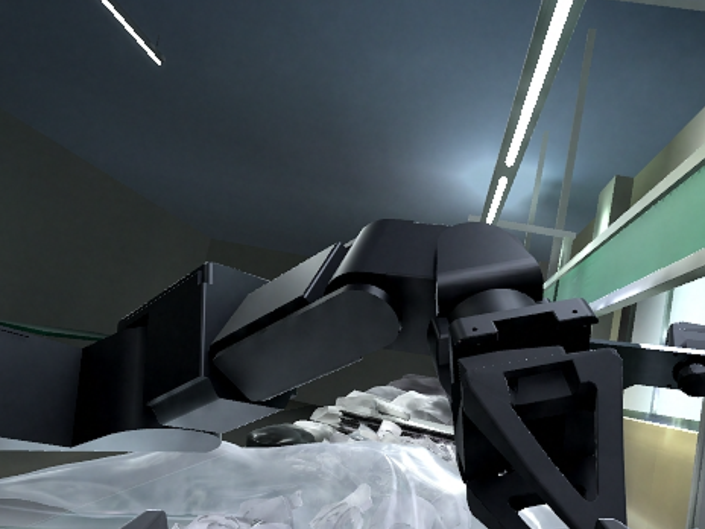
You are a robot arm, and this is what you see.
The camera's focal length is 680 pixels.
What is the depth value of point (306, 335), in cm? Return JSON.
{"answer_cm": 41.7}
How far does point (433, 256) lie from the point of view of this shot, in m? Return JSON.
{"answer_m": 0.387}
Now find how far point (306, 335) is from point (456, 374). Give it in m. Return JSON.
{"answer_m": 0.127}
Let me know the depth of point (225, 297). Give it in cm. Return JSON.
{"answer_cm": 50.2}
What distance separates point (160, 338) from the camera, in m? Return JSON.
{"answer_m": 0.515}
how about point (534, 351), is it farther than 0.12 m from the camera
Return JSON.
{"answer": true}
